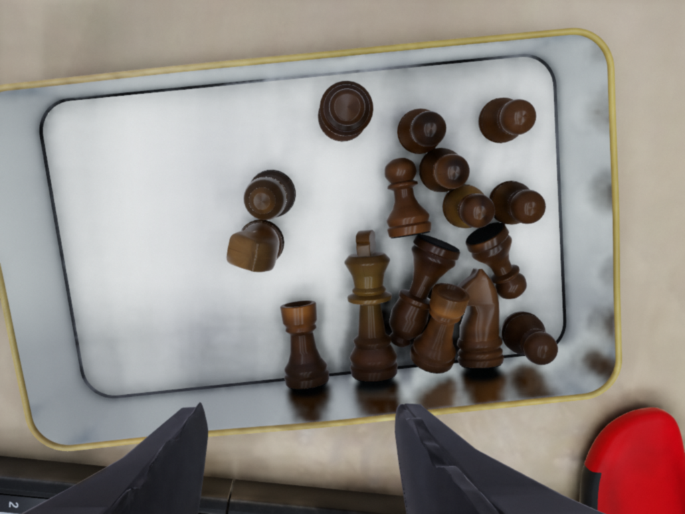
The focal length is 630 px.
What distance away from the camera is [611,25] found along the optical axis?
0.232 meters

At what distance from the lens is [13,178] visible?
0.205 meters

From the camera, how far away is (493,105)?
0.223 m

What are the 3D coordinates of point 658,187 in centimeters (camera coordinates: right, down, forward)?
(12.2, -2.7, 24.2)

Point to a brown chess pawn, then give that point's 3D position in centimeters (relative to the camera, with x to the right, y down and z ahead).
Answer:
(535, 343), at (6.7, 3.0, 21.8)

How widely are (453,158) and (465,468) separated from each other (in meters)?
0.125

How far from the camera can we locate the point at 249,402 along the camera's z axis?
22.5 cm

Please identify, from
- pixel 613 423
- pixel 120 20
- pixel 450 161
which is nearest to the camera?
pixel 450 161

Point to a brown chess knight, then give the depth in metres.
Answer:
[483,338], 0.228 metres

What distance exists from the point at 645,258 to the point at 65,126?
226mm

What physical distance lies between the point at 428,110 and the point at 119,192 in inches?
4.61

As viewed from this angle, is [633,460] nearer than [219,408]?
No

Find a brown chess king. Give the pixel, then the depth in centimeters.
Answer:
[378, 365], 22.7 centimeters

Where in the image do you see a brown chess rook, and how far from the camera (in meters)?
[435,359], 0.228 meters

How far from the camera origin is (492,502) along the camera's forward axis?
8.7 cm

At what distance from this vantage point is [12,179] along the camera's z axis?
0.204 meters

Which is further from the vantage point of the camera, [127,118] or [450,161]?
[127,118]

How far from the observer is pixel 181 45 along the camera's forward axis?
9.00 inches

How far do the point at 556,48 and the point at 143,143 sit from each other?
0.149 meters

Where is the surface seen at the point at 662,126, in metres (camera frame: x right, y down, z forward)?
(0.122, -0.050, 0.238)

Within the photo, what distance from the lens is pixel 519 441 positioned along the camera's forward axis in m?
0.257
